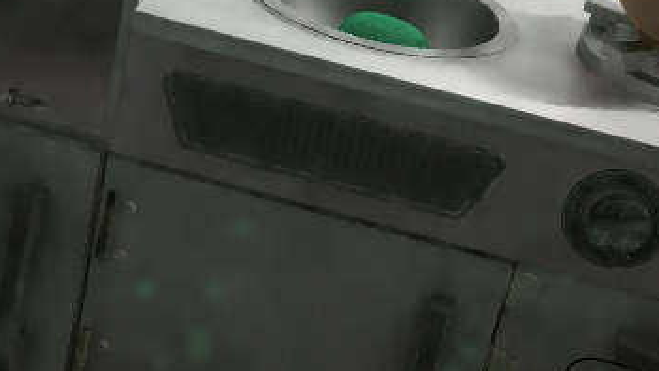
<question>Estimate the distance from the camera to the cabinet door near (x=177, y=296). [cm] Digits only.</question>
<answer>100.9</answer>
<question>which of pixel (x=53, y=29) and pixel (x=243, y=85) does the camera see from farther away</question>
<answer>pixel (x=53, y=29)</answer>
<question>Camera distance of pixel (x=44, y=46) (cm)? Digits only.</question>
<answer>108.9</answer>
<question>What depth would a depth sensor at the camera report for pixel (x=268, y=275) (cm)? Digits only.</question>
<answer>99.3</answer>
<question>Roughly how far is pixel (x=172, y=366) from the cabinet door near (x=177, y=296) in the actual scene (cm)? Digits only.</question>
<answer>4.8</answer>
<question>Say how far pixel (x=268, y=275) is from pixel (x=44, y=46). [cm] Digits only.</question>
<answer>22.5</answer>
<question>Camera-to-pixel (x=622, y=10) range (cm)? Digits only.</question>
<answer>104.0</answer>
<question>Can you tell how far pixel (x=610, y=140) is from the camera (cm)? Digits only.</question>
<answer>91.9</answer>
